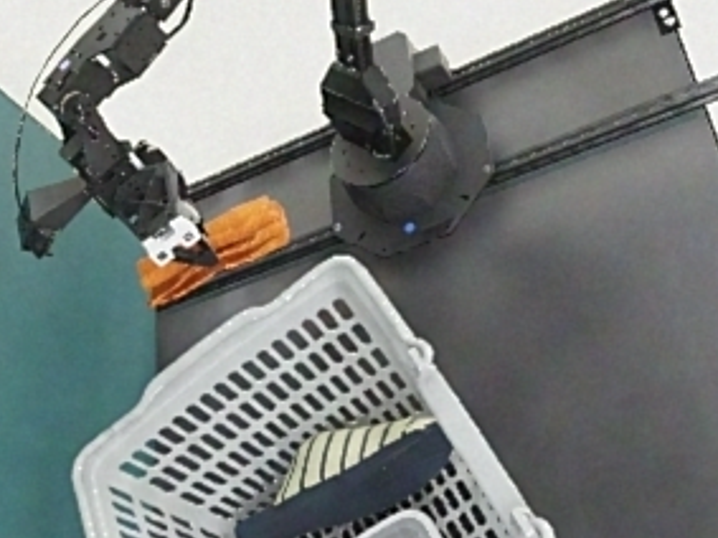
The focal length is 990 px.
What distance separates point 19,308 from the camera?
1.089 meters

Point 133,282 farther than point 567,244 by?
0.219 meters

Quick one: point 511,183 nearer the lens than point 673,531? Return a boolean.
false

